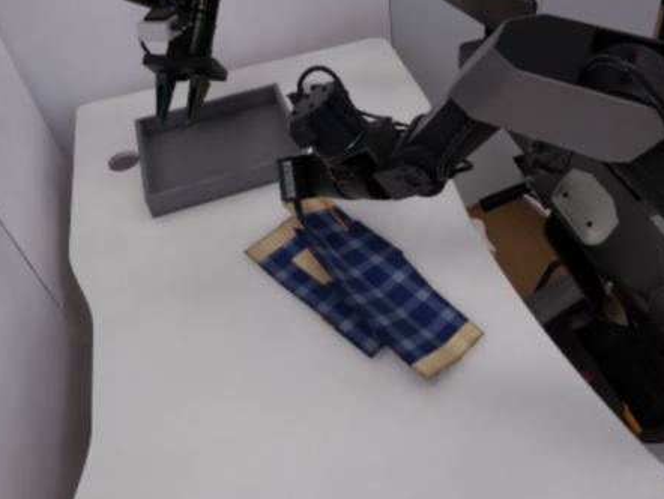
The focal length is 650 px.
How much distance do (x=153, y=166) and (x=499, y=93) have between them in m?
0.720

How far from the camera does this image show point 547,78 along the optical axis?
16.85 inches

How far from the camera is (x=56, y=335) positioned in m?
0.901

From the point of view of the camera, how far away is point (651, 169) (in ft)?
1.518

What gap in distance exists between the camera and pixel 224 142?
3.514 ft

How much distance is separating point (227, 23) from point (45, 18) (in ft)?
1.006

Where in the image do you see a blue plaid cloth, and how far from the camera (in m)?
(323, 244), 0.836 m

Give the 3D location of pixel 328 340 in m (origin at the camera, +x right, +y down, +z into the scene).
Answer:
(-0.003, 0.107, 0.795)

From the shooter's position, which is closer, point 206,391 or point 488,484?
point 488,484

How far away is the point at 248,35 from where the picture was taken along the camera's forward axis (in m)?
1.221

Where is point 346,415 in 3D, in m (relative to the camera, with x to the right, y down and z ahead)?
(0.017, 0.178, 0.728)

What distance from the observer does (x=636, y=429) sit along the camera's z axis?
3.724 ft

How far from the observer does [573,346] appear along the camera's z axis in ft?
4.166

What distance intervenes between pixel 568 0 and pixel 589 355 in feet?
2.764

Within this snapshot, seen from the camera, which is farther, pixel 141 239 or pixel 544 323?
pixel 544 323

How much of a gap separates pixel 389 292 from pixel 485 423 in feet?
0.631

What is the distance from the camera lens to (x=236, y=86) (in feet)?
3.895

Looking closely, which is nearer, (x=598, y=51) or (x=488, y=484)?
(x=598, y=51)
